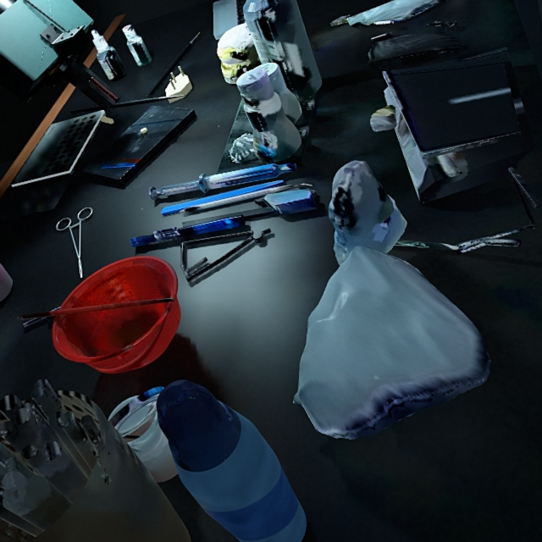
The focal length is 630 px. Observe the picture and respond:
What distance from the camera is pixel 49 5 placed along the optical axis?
2.498 feet

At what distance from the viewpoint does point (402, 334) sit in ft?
1.31

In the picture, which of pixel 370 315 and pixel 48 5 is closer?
pixel 370 315

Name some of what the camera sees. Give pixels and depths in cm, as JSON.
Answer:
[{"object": "crumpled white cloth", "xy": [376, 300], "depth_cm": 42.5}, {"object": "blue lotion bottle", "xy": [272, 513], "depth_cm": 33.8}]

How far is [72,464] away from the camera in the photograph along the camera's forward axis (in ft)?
0.95

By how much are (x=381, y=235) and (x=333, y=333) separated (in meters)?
0.09

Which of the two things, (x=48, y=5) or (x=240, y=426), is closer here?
(x=240, y=426)

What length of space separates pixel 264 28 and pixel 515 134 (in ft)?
1.00

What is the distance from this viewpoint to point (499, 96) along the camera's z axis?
22.45 inches

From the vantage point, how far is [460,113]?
568mm

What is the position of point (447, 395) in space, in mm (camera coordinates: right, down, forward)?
(102, 72, 362)

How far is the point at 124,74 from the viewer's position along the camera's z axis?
1.00m

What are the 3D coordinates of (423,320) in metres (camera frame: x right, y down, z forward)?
(0.097, 0.031, 0.400)

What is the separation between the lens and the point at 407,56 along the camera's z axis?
731 millimetres

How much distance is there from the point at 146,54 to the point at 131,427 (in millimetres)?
754

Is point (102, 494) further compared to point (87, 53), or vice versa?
point (87, 53)

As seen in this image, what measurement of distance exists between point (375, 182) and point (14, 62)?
0.47 metres

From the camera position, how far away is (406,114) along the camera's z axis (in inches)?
23.49
